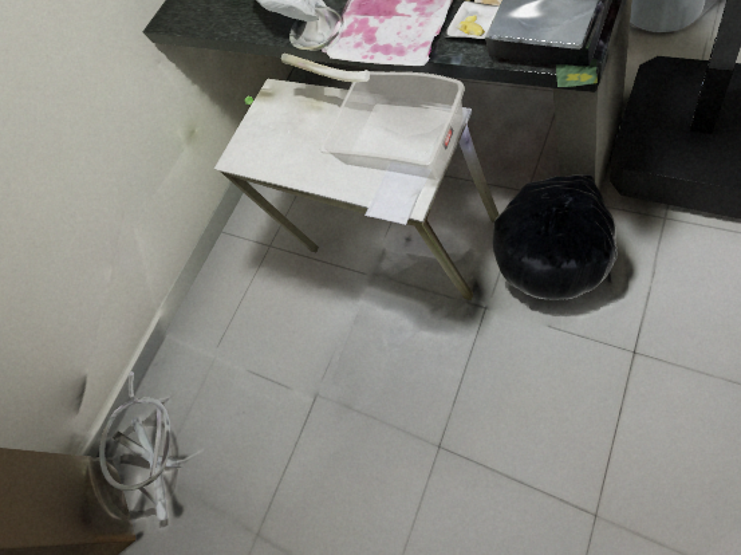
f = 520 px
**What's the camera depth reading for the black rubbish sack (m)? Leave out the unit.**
1.85

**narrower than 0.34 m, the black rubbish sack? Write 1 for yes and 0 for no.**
0

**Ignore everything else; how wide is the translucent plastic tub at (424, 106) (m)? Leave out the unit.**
0.41

